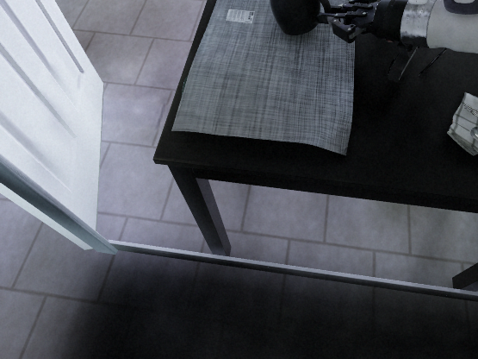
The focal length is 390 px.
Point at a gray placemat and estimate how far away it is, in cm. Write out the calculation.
Pixel: (225, 77)
Endpoints: (193, 58), (353, 80)
Size in pixels = √((353 - 193)² + (80 - 58)²) = 162 px
True size ≈ 33.4 cm
Depth = focal length × true size / size in pixels = 390 × 33.4 / 162 = 80.4 cm
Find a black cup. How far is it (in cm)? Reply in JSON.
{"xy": [297, 11], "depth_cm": 78.7}
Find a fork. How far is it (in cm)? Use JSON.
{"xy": [472, 110], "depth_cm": 73.0}
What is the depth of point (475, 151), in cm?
72.5
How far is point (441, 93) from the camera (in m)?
0.80
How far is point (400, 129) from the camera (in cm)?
75.3
